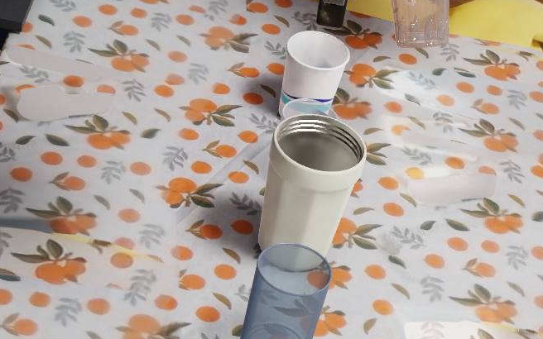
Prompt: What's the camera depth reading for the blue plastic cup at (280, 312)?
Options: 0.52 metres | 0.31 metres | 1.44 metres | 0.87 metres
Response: 1.44 metres

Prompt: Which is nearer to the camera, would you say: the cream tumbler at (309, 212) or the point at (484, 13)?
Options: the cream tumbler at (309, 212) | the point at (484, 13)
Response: the cream tumbler at (309, 212)

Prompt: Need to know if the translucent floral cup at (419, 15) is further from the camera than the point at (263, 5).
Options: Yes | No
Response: No

